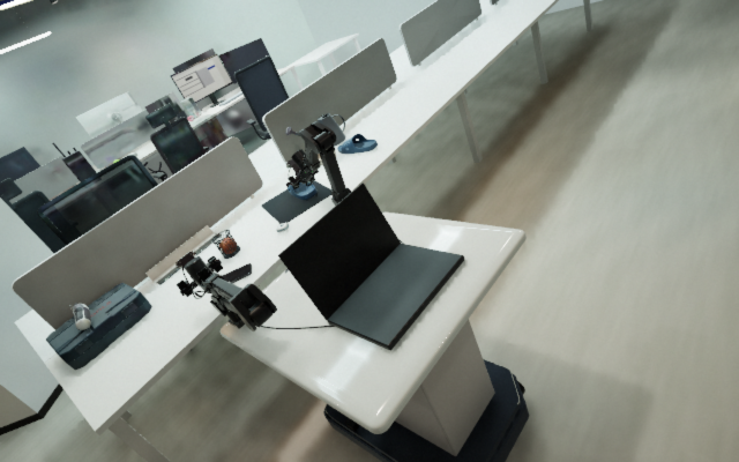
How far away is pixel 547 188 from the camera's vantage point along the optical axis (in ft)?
9.104

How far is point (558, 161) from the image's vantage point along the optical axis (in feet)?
9.801

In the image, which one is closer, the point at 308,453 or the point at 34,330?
the point at 308,453

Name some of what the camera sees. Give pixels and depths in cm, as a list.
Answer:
- dark blue box (80, 347): 166.7 cm
- laptop (323, 260): 132.2 cm
- small rounded cylinder (86, 317): 171.2 cm

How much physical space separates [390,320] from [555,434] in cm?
84.6

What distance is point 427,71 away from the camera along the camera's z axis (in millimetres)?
3225

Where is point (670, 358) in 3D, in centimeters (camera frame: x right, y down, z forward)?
(111.4, 47.2, 162.6)

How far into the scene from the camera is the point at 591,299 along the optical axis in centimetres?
196.9

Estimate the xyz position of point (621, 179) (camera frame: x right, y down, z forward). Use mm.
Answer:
(1478, -301, 2571)

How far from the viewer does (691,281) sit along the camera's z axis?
185.4cm

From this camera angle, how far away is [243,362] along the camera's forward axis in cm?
253.7

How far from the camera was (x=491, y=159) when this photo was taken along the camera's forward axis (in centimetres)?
335.3

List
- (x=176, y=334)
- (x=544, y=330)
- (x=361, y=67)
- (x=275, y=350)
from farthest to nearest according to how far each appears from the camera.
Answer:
(x=361, y=67) → (x=544, y=330) → (x=176, y=334) → (x=275, y=350)

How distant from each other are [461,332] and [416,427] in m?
0.428

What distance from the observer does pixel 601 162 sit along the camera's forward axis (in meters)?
2.789

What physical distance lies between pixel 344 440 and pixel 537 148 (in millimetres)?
2430

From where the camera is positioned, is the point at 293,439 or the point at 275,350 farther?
the point at 293,439

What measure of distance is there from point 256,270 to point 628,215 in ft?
6.275
